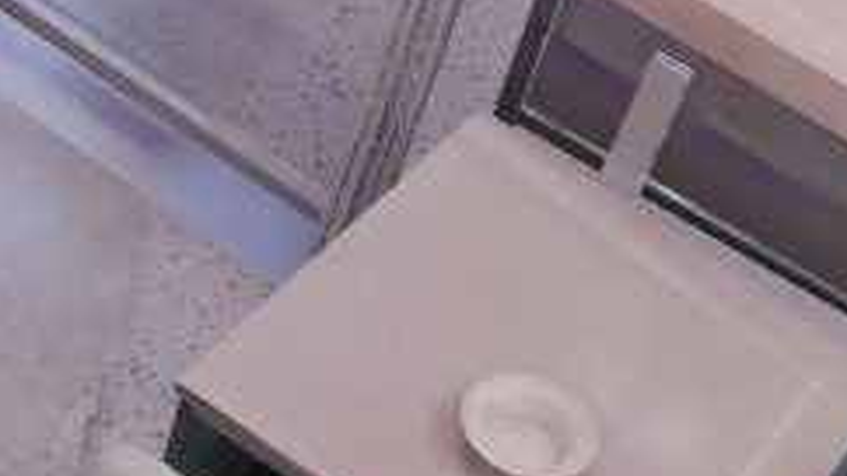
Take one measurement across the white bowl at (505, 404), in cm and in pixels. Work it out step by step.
Physical size ~ 15.1 cm
Edges: (462, 425), (595, 425)
Size in the image = 595 - 462 = 133 px
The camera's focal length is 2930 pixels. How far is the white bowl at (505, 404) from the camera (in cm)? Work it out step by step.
Depth = focal length * physical size / size in the image = 2930 * 15.1 / 133 = 332.7 cm
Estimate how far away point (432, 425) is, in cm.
318.9
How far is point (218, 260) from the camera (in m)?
4.505
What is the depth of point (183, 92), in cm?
467.6
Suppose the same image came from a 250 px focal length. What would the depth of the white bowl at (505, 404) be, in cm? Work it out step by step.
Depth = focal length * physical size / size in the image = 250 * 15.1 / 133 = 28.4 cm
